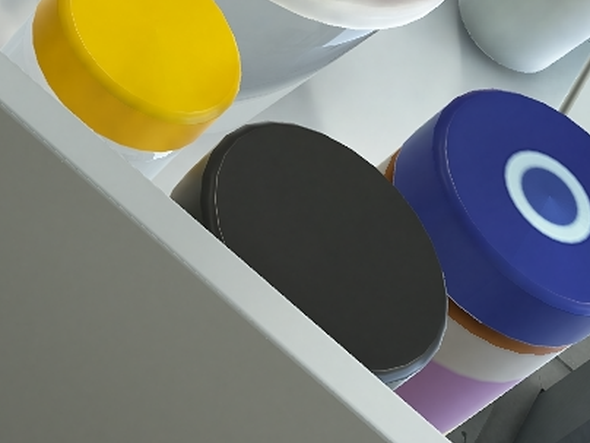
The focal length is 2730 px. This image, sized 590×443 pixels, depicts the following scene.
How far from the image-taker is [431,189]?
0.93m

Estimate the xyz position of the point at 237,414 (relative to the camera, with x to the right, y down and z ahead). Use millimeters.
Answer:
(-16, 54, 759)

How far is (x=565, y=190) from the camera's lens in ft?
3.12

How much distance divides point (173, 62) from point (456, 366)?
0.15m

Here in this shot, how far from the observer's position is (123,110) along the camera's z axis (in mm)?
910

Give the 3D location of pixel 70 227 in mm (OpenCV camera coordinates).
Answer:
(-61, 2, 740)

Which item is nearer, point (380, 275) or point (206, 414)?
point (206, 414)

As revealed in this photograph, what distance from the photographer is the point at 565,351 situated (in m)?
2.09

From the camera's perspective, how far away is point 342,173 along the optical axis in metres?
0.84

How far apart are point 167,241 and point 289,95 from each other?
1.412 ft

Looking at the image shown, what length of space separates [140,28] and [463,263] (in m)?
0.14

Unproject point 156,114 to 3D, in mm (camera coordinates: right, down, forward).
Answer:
(-46, -36, 912)

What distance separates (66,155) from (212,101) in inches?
8.08

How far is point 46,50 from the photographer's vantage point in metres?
0.92

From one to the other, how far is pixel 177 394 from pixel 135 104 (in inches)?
6.71

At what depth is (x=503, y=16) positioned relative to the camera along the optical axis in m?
1.21

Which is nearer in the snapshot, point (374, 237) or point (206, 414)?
point (206, 414)

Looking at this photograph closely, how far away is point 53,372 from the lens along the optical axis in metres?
0.78

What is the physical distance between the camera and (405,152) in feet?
3.11
